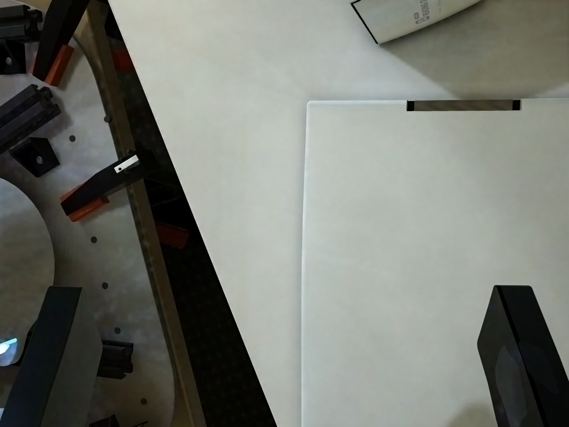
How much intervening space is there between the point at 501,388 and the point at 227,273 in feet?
0.688

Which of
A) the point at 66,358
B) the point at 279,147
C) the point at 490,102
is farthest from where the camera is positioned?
the point at 279,147

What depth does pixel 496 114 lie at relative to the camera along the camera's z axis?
0.247m

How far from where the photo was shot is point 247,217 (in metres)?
0.321

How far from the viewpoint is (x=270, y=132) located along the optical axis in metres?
0.314

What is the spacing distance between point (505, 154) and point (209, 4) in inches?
6.44

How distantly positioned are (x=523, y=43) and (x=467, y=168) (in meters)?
0.072

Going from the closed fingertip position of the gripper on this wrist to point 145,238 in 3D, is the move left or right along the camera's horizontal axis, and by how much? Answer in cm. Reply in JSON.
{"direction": "left", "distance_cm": 12.2}

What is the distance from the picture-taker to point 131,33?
1.077 ft

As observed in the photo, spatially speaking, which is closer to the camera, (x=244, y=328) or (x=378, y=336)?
(x=378, y=336)

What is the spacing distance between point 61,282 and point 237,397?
85.2 cm

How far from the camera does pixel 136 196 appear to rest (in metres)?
0.551

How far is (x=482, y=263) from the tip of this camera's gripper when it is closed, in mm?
130

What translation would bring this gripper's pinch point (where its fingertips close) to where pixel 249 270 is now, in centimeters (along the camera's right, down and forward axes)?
(-1.9, 1.4, 17.4)

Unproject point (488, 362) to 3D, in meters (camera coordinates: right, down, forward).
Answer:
(0.045, 0.033, 0.139)

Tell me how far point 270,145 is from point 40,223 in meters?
0.288

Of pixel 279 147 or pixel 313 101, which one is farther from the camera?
pixel 279 147

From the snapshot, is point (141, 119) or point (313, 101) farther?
point (141, 119)

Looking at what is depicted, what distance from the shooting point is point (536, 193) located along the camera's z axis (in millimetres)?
246

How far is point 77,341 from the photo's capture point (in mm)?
128

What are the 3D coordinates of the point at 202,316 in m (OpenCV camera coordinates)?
(-0.173, 0.219, 1.342)

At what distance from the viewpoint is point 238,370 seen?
4.370ft

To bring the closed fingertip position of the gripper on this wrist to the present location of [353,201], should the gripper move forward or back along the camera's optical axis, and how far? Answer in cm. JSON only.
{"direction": "forward", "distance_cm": 11.5}

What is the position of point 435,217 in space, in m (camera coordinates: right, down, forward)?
(0.061, 0.002, 0.256)

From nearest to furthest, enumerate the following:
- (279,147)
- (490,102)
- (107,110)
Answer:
(490,102)
(279,147)
(107,110)

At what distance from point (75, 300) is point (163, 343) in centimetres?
42.5

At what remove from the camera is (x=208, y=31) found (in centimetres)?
31.7
